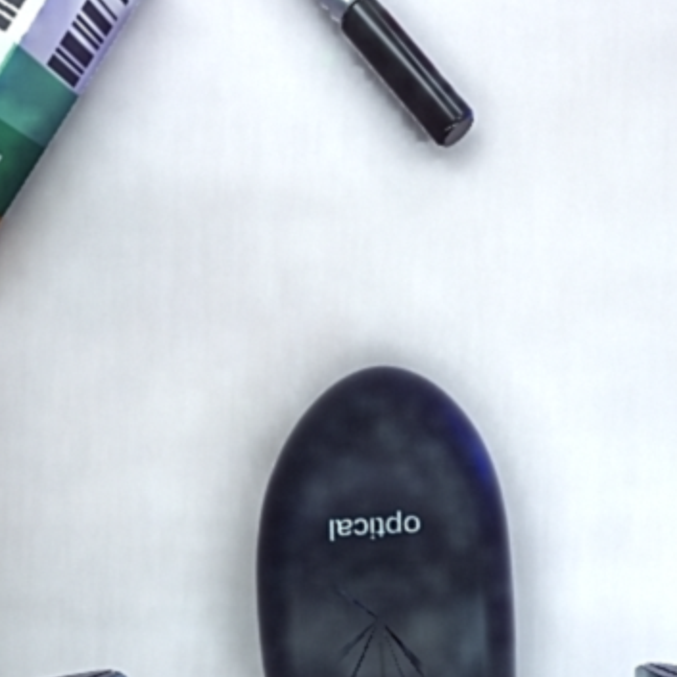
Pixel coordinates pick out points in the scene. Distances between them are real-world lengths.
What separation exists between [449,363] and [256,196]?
6.8 centimetres

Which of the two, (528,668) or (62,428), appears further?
(62,428)

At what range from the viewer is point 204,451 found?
192 mm

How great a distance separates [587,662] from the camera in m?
0.169

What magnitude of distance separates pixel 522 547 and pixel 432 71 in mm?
120

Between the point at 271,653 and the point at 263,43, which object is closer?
the point at 271,653

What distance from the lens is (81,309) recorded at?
0.662 feet

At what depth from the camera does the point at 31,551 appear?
19.7cm

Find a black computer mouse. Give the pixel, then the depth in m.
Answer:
[428, 570], 0.143 m

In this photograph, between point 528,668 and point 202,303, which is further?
point 202,303

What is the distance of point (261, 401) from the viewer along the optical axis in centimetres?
19.1

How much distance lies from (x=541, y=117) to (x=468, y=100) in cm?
1.9

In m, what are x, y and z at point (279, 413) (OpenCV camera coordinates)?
(-0.015, 0.020, 0.190)

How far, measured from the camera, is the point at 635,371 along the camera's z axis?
0.175 metres

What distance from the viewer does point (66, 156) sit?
0.680ft

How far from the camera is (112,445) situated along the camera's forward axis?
7.73 inches

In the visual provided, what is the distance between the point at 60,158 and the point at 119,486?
3.52 inches

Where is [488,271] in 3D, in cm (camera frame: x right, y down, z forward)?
(3.9, -1.7, 18.4)
